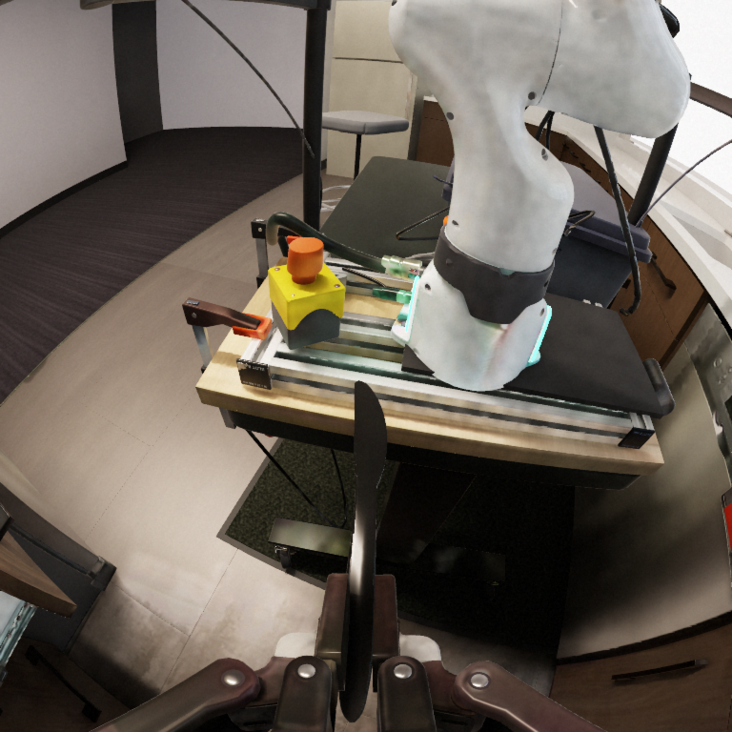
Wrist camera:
**Depth of the stool at (383, 125) from the viewer in inches? A rough figure will do. Leave out the unit.**
64

**Find which of the emergency stop box at (296, 292) and the spot at (160, 343) lies farther from the camera.**
spot at (160, 343)

**Can you tell how far the spot at (718, 473) is from the camera in inches? A rough figure will do. Leave out the unit.**
17

**How far away from the viewer does the spot at (261, 257) sit in inches? A rough figure will do. Leave out the unit.**
24

